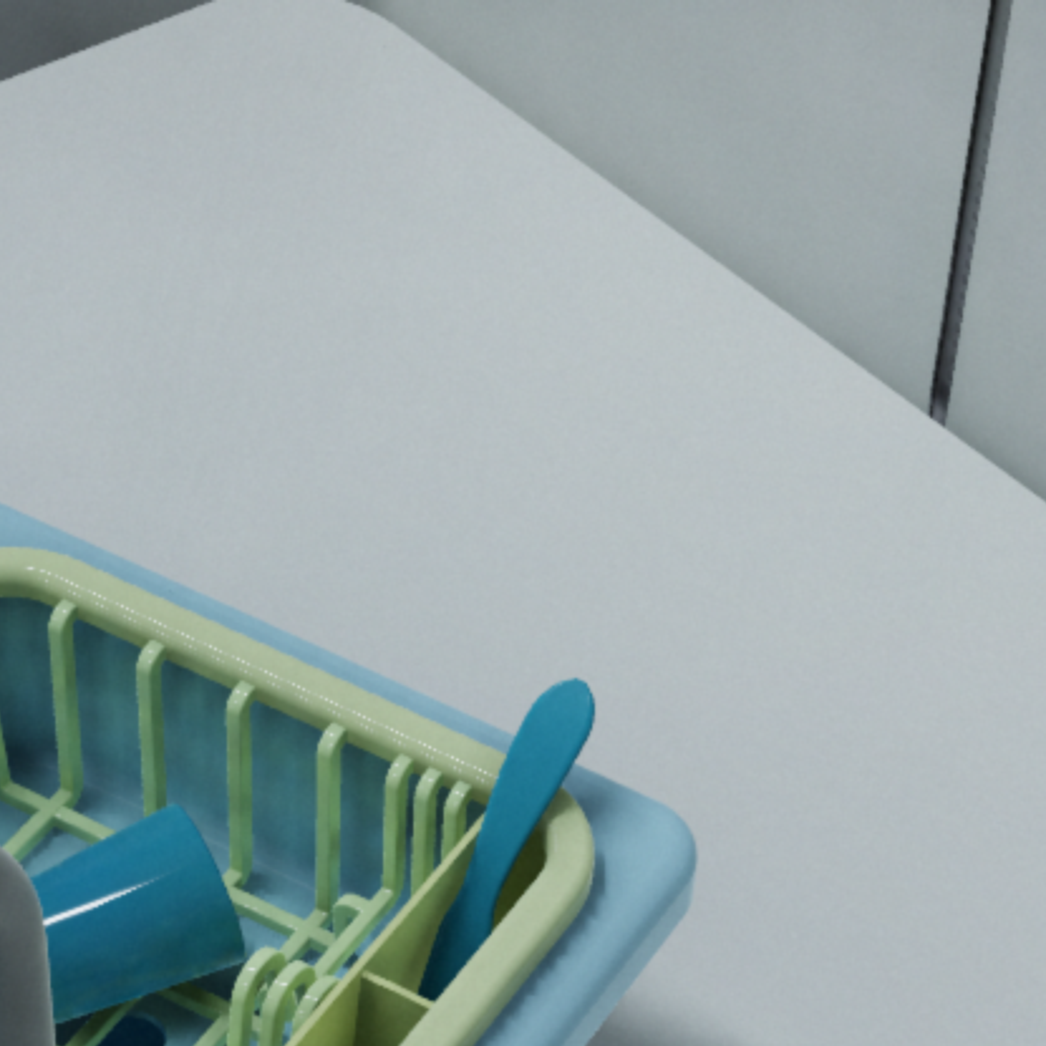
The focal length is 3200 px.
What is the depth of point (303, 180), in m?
1.06
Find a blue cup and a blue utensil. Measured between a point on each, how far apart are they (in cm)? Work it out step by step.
Blue cup: at (127, 946), depth ~ 72.9 cm
Blue utensil: at (507, 827), depth ~ 72.4 cm
Gap in the image plane ~ 9.1 cm
Depth gap = 72.9 - 72.4 = 0.5 cm
Distance = sqrt(gap in the image plane**2 + depth gap**2) = sqrt(9.1**2 + 0.5**2) = 9.1 cm
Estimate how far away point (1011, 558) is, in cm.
97.4
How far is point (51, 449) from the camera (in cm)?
95.0
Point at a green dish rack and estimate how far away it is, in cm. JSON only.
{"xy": [540, 898], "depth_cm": 71.0}
